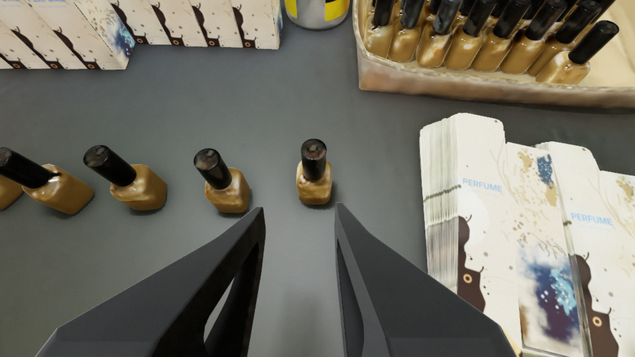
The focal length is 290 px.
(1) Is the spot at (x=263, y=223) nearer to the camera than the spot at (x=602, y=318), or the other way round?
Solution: the spot at (x=263, y=223)
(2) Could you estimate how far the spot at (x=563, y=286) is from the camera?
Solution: 0.177m
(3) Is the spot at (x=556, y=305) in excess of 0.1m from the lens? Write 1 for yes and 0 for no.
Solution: 1
